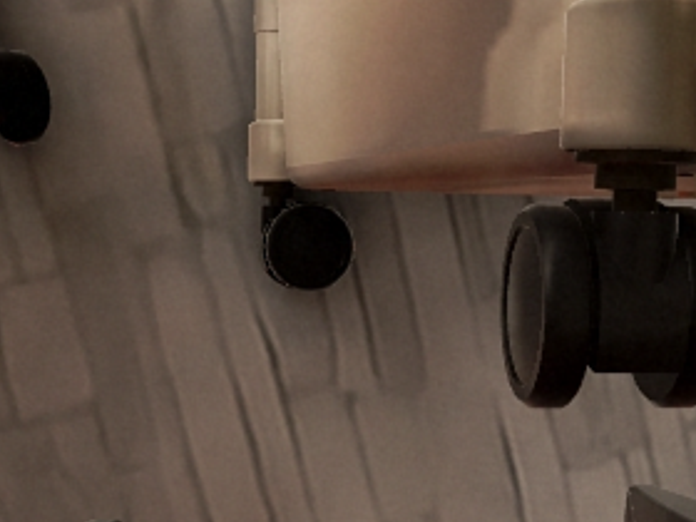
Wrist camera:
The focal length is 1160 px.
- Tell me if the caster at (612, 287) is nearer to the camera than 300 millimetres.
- Yep.
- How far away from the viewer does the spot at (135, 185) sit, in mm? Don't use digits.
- Three hundred ninety-five millimetres.
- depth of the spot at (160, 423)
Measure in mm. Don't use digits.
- Three hundred ninety-seven millimetres.
